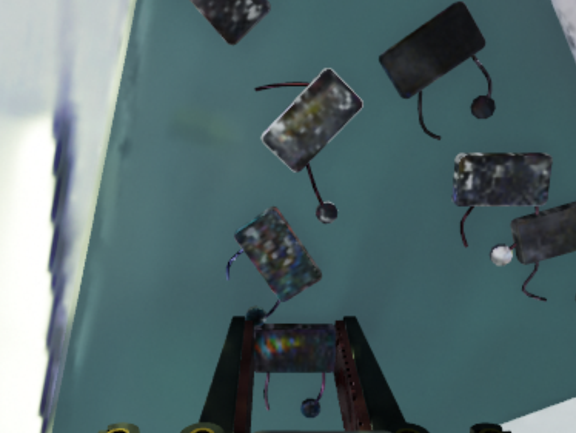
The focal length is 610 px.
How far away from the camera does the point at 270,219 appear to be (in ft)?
0.673

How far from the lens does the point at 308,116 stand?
0.197 m

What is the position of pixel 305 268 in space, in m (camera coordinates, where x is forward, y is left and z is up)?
(0.210, -0.006, -0.018)

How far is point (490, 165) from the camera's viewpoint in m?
0.202

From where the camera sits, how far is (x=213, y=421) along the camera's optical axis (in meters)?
0.153

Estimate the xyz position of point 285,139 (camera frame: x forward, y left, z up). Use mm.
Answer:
(199, 1, 25)

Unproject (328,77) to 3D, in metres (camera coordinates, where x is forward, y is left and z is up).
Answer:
(0.194, -0.013, 0.043)

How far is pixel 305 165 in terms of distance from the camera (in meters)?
0.202

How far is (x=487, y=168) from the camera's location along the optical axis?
20.2 cm

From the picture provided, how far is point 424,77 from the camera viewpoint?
0.194 meters

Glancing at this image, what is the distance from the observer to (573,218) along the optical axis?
207 mm

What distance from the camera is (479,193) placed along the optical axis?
204mm
